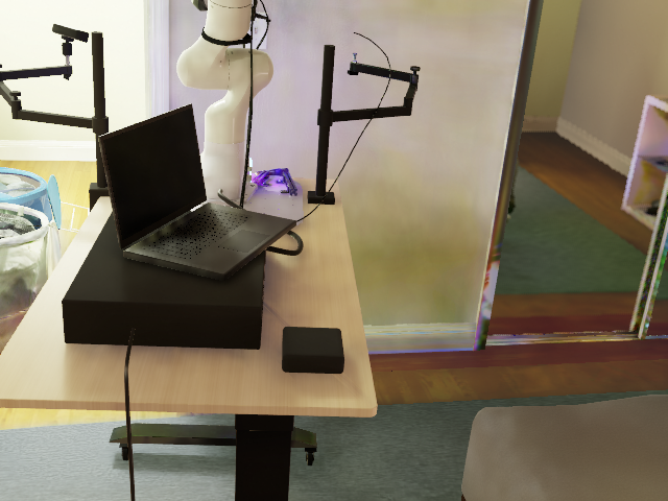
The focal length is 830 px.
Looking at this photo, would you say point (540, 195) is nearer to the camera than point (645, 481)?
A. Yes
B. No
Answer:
B. No
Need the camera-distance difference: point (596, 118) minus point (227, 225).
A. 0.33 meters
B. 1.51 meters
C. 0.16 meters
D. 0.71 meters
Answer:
B. 1.51 meters
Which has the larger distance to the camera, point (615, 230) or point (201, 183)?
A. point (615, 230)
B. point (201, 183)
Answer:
A. point (615, 230)
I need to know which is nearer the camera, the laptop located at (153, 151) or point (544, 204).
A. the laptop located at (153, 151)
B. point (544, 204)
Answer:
A. the laptop located at (153, 151)
